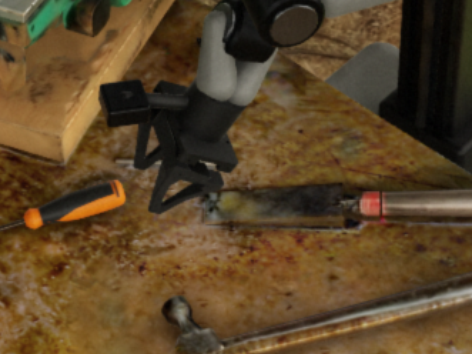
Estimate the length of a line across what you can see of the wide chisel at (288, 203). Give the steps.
Physical span: about 18.0 cm
Edge pixels: (205, 208), (379, 199)
Apparent span = sqrt((379 - 205)^2 + (208 - 199)^2) = 174 px
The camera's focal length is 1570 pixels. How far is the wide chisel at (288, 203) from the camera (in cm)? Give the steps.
Distance from the camera = focal length * physical span / apparent span = 1570 * 18.0 / 174 = 162.4 cm
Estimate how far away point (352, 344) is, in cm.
152.8
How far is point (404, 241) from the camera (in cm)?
160.1
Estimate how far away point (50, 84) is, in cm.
175.1
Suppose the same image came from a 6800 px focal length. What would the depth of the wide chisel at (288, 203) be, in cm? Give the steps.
Distance from the camera = focal length * physical span / apparent span = 6800 * 18.0 / 174 = 703.4 cm
